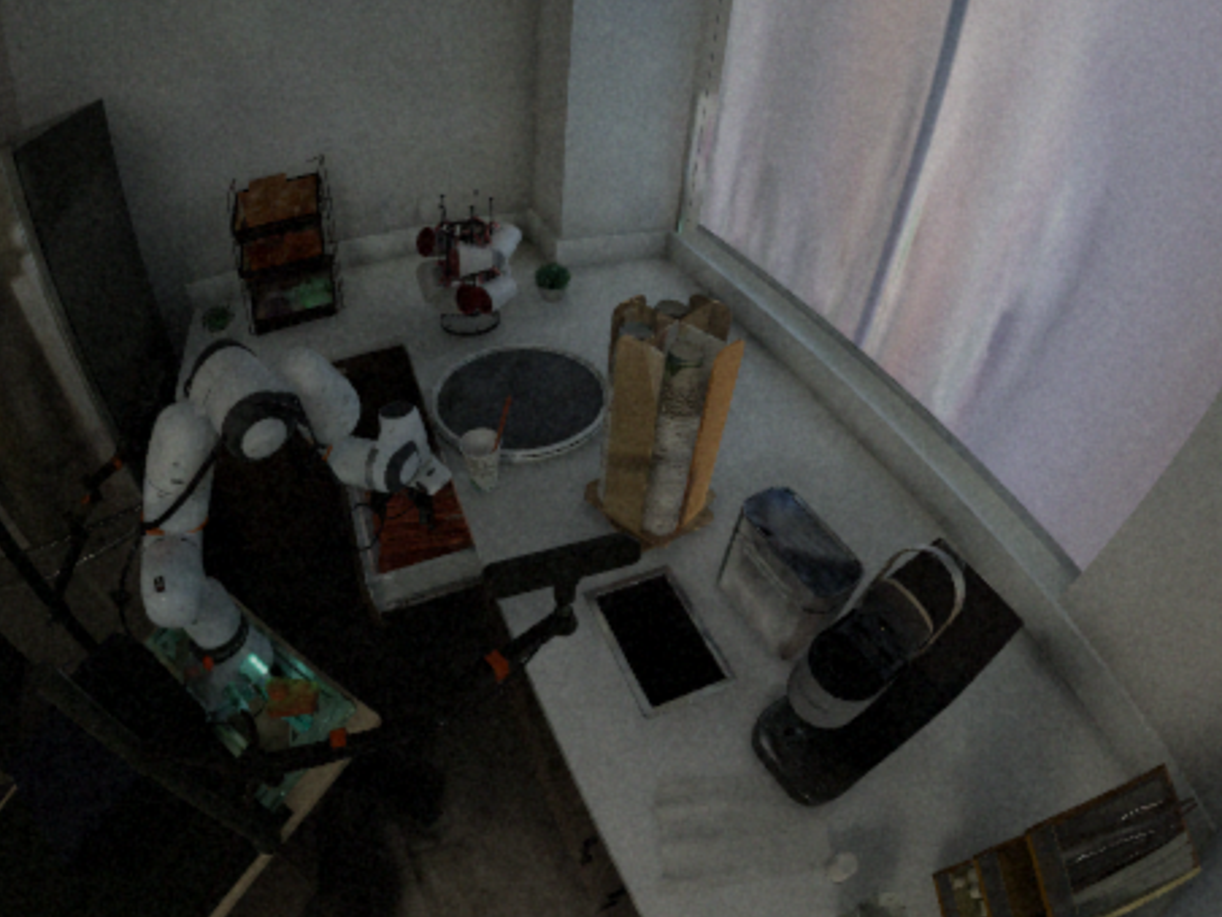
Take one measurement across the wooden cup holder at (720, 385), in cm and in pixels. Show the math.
True span ≈ 20.4 cm
Opposite edges: (611, 414), (721, 431)
Span in the image = sqrt((721 - 611)^2 + (431 - 414)^2) = 111 px
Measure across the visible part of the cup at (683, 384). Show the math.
True span ≈ 13.6 cm
Opposite edges: (678, 421), (690, 341)
Span in the image = sqrt((690 - 678)^2 + (421 - 341)^2) = 81 px
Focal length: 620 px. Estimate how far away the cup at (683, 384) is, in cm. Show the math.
Depth = focal length * true span / span in the image = 620 * 13.6 / 81 = 104.1 cm
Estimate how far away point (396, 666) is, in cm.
194.7
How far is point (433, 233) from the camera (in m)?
1.579
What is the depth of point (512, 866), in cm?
155.4
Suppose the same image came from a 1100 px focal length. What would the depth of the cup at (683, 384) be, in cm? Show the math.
Depth = focal length * true span / span in the image = 1100 * 13.6 / 81 = 184.7 cm
